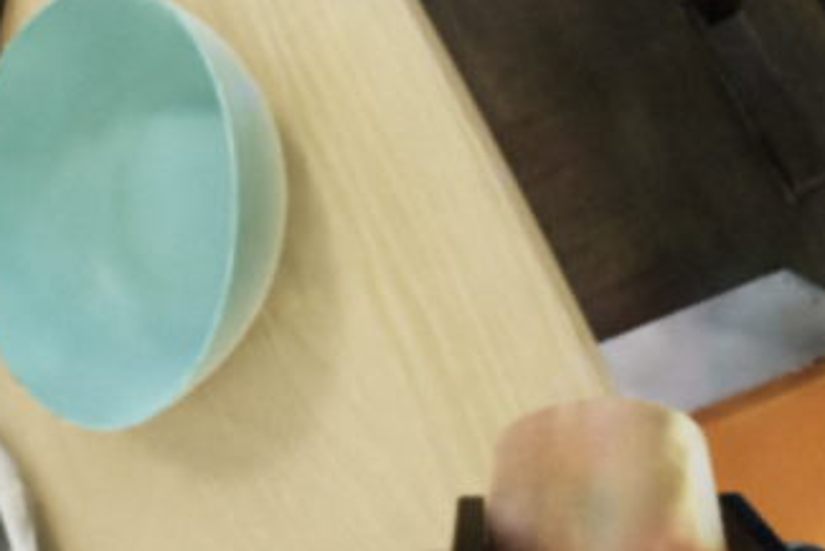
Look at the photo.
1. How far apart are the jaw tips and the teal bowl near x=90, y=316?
24.9 cm.
